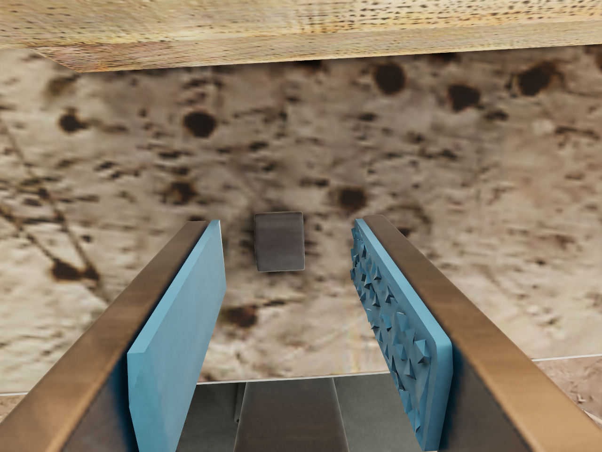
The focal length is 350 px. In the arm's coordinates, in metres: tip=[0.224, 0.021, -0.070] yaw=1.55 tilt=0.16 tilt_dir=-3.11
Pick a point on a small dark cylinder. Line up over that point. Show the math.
Small dark cylinder: at (277, 246)
Where the gripper would land: (287, 238)
Offset right in the image: about -0.003 m
Offset up in the image: about -0.002 m
Image right, in the arm's axes = (cos(yaw), sin(yaw)) = (cos(1.55), sin(1.55)) = (0.021, 1.000)
Image up, in the arm's axes = (-sin(yaw), cos(yaw)) = (-1.000, 0.021)
Move = offset right * image right + offset up * image up = -0.003 * (0.021, 1.000) + (-0.002) * (-1.000, 0.021) = (0.002, -0.003) m
New position = tip + move = (0.224, 0.021) + (0.002, -0.003) = (0.226, 0.018) m
Distance to move = sqrt(0.002^2 + (-0.003)^2) = 0.004 m
Lined up already (within 0.02 m)? 0.004 < 0.02, so yes
